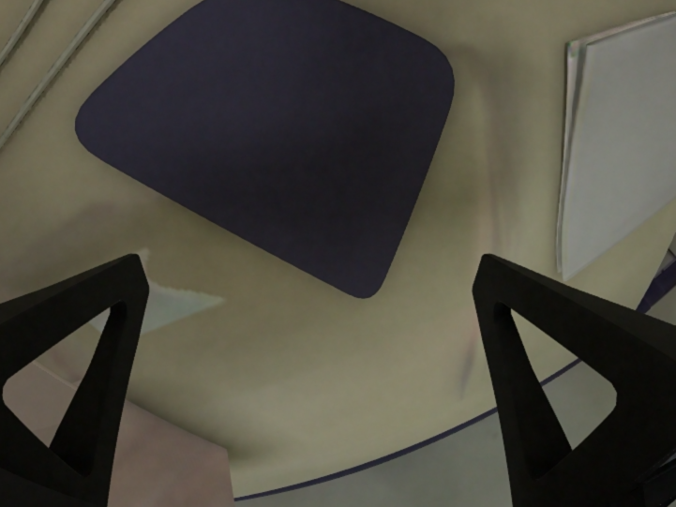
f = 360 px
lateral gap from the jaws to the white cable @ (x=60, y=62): Left 76 millimetres
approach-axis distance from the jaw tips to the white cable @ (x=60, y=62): 19 millimetres
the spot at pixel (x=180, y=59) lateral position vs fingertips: Left 39 millimetres
